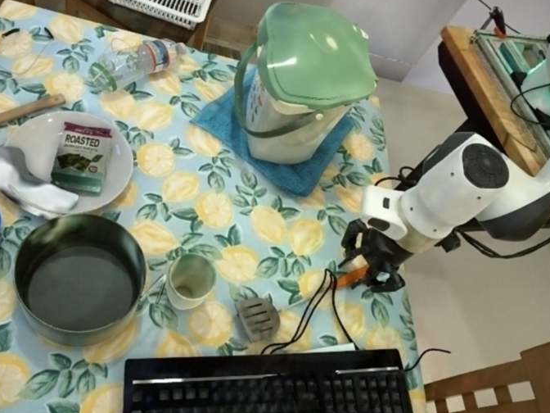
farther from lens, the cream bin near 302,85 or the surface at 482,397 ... surface at 482,397
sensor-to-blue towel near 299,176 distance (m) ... 1.017
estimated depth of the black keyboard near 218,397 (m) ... 0.715
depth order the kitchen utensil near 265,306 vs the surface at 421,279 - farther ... surface at 421,279
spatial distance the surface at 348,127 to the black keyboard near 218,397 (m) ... 0.676
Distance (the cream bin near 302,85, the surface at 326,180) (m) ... 0.275
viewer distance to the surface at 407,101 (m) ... 2.499
